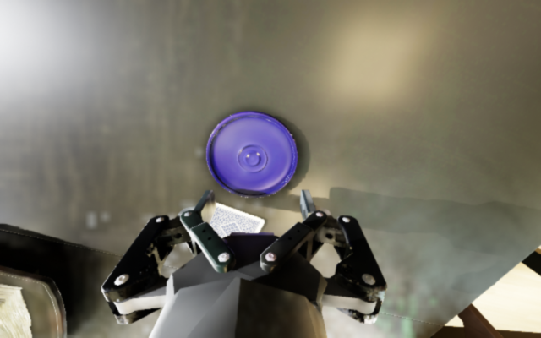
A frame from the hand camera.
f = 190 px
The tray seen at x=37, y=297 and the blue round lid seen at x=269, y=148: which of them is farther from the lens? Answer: The tray
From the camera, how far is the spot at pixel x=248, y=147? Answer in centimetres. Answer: 18.2 cm
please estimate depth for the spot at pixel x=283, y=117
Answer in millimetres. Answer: 176 mm
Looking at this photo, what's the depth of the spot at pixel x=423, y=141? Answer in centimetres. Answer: 18.7 cm
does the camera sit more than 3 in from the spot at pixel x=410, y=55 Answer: Yes
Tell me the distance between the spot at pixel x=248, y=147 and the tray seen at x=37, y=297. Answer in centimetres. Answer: 29.9 cm
